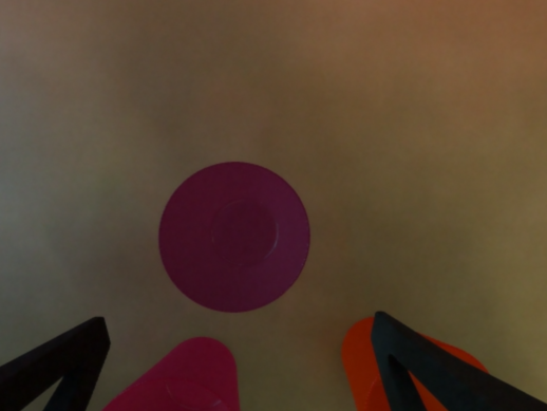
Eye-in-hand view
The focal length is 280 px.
depth at the point at [460, 393] (centimetres): 6.0
range to the point at [25, 358] (centimetres): 7.3
the purple cup at [243, 237] distance to camera (centimetres): 22.8
